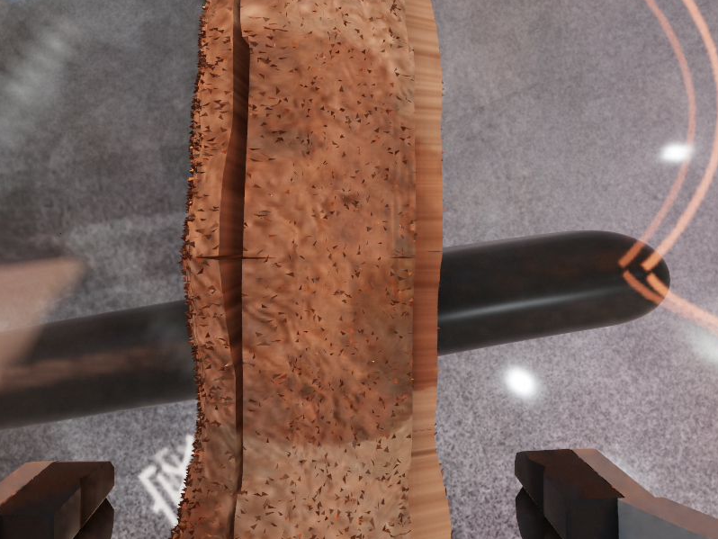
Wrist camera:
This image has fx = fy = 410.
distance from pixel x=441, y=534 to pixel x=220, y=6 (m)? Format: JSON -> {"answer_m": 0.153}
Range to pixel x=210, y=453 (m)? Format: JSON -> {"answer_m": 0.101}
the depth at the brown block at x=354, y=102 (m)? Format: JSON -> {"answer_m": 0.086}
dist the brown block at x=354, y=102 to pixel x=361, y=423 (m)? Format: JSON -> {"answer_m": 0.071}
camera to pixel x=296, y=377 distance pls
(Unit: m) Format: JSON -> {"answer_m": 0.093}
